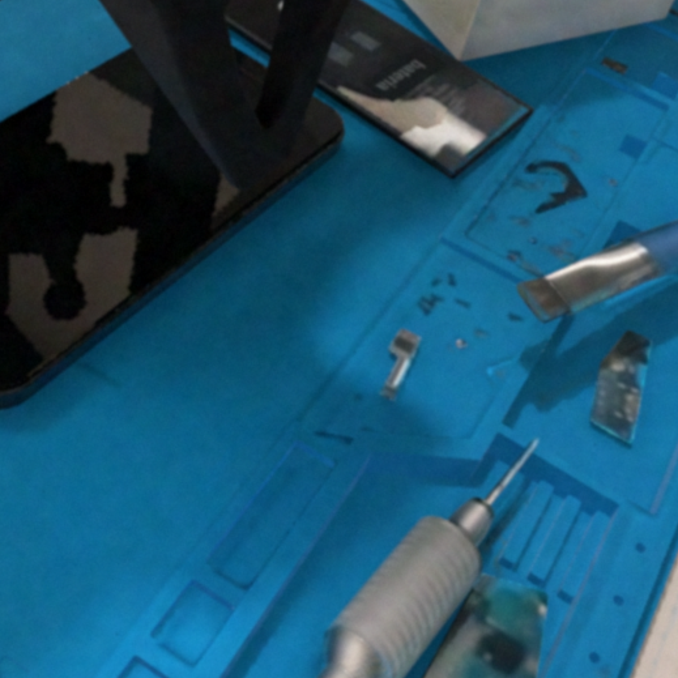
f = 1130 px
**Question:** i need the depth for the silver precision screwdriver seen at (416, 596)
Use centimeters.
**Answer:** 22.0 cm

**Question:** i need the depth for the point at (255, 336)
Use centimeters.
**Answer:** 27.5 cm

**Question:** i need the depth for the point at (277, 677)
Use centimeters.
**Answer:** 22.2 cm

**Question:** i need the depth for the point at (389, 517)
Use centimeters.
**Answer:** 25.0 cm

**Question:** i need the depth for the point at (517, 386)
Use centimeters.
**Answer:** 27.0 cm

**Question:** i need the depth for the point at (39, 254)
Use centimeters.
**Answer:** 26.5 cm

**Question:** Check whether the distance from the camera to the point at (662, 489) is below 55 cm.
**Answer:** yes

